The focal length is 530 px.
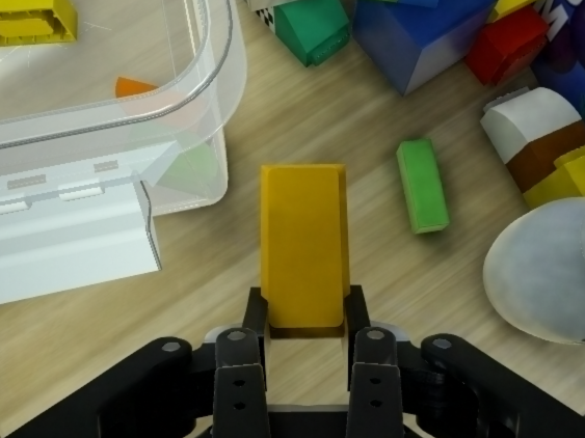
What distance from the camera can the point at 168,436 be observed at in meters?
0.148

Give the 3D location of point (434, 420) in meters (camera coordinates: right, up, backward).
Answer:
(0.041, -0.058, -0.152)

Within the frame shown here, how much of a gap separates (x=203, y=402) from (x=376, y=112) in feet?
0.672

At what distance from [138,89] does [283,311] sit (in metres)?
0.151

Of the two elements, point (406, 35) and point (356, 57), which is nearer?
point (406, 35)

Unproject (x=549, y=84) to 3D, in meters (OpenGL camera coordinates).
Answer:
(0.146, 0.076, -0.300)

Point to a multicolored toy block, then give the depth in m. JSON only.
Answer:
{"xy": [540, 131], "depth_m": 0.267}

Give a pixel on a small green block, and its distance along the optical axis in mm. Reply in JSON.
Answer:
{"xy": [422, 202], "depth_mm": 275}

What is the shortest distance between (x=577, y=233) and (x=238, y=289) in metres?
0.162

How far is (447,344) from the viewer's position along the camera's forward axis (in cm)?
14.8

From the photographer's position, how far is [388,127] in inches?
11.94

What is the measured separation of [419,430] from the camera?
10.36 inches

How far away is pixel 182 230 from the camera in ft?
0.950

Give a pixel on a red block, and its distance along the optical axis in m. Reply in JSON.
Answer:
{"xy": [500, 61], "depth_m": 0.283}

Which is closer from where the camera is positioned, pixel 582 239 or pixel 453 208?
pixel 582 239

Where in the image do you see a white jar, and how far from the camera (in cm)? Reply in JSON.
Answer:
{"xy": [569, 277], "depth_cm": 20.3}

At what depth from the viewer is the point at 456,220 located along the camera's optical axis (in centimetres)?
28.9

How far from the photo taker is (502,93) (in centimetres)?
30.8

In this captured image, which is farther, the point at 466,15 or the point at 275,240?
the point at 466,15

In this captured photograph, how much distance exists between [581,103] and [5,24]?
313mm

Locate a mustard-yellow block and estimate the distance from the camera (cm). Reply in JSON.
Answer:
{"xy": [299, 295], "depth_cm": 18.5}

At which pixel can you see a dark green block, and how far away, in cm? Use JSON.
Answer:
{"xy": [317, 29], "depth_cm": 29.6}

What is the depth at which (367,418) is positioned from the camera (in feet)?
0.370
